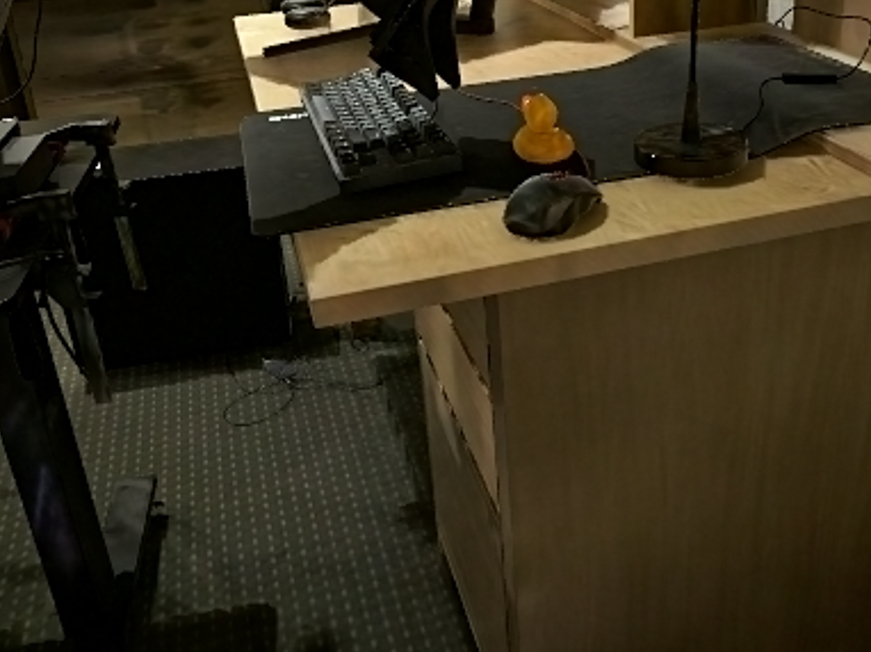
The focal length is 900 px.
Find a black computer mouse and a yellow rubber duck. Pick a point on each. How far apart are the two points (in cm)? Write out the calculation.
Black computer mouse: pixel (534, 219), depth ≈ 82.4 cm
Yellow rubber duck: pixel (552, 149), depth ≈ 97.3 cm
Gap across the image ≈ 7.9 cm
Depth gap = 97.3 - 82.4 = 14.9 cm
Straight-line distance = √(gap across the image² + depth gap²) = √(7.9² + 14.9²) = 16.9 cm
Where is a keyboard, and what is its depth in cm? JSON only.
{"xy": [377, 133], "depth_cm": 101.8}
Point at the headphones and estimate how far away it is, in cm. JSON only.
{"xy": [304, 17], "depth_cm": 166.7}
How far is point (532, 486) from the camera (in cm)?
90.4
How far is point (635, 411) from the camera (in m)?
0.907
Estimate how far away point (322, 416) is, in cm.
185.8
